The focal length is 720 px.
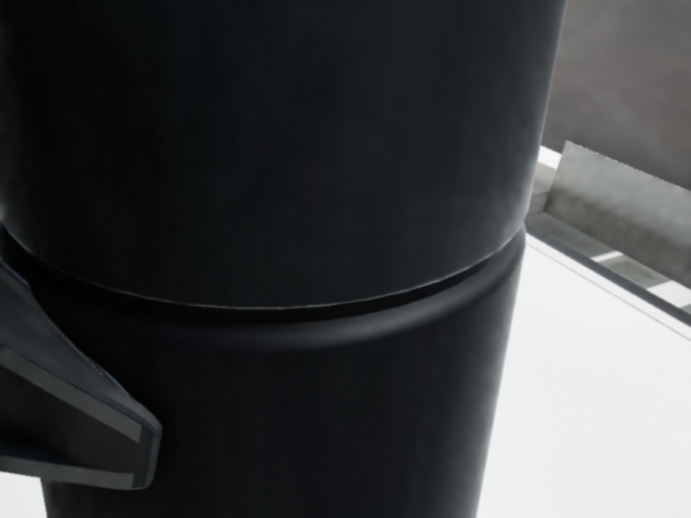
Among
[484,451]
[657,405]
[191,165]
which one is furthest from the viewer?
[657,405]

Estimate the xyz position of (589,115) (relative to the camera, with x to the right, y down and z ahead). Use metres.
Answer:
(0.244, -0.143, 0.723)

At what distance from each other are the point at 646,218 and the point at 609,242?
44 millimetres

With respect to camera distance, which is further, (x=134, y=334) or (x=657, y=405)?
(x=657, y=405)

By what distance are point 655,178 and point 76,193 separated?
645 mm

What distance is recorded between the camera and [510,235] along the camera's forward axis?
0.249 ft

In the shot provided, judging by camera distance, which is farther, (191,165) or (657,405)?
(657,405)

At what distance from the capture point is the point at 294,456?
2.68 inches

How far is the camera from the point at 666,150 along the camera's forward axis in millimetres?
655

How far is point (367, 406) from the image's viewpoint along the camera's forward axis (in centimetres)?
6.8

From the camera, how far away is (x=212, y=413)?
0.214 feet

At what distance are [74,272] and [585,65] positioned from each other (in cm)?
72.7

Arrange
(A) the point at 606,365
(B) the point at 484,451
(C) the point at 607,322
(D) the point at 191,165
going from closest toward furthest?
1. (D) the point at 191,165
2. (B) the point at 484,451
3. (A) the point at 606,365
4. (C) the point at 607,322

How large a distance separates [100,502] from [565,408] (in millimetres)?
392

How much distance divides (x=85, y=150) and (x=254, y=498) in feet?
0.118

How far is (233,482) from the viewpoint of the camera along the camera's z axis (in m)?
0.069

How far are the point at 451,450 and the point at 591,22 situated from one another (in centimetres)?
70.2

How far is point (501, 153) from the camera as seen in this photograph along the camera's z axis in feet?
0.221

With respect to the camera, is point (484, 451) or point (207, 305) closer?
point (207, 305)

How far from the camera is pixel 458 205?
65 millimetres

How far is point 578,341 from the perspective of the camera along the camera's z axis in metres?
0.494

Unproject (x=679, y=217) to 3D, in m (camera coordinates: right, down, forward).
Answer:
(0.283, -0.035, 0.612)

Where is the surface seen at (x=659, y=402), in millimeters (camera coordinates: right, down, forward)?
(191, 87, 438)
